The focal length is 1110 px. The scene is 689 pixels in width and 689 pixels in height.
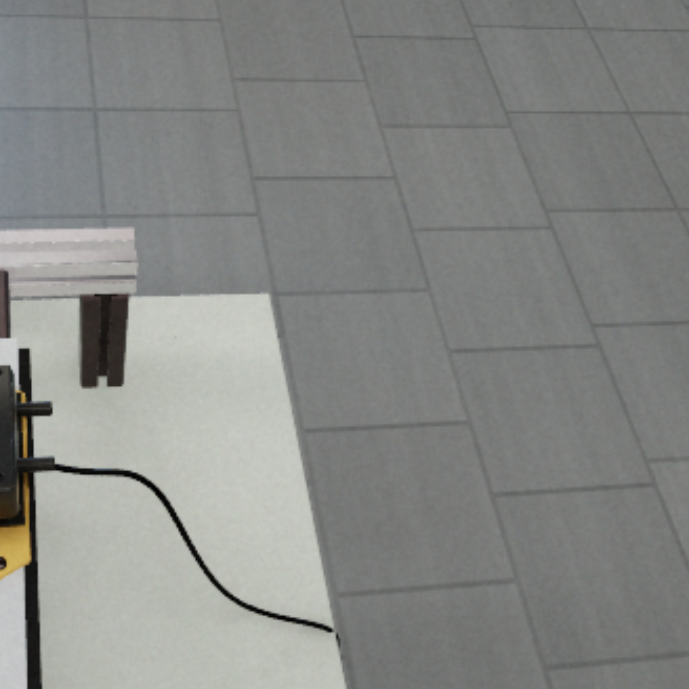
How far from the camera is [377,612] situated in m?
1.731

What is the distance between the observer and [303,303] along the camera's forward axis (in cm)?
208.3

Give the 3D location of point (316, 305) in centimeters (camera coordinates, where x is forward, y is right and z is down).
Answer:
(208.6, -5.5, -7.3)

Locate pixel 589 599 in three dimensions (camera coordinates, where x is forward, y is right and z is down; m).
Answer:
(1.821, 0.393, 0.412)

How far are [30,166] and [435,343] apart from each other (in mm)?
864

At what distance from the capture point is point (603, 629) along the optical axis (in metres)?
1.794

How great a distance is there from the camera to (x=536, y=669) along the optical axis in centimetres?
172.8

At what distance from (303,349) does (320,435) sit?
7.28 inches

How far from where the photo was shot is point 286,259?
214.3 centimetres

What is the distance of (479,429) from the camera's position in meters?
1.986

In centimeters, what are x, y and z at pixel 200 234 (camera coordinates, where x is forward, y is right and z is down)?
(213.9, -27.9, -21.3)

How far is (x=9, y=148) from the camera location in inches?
85.83

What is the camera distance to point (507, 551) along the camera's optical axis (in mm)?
1845

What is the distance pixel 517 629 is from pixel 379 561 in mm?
239

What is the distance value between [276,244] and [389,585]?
28.64 inches

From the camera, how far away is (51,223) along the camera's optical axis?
208.2 cm
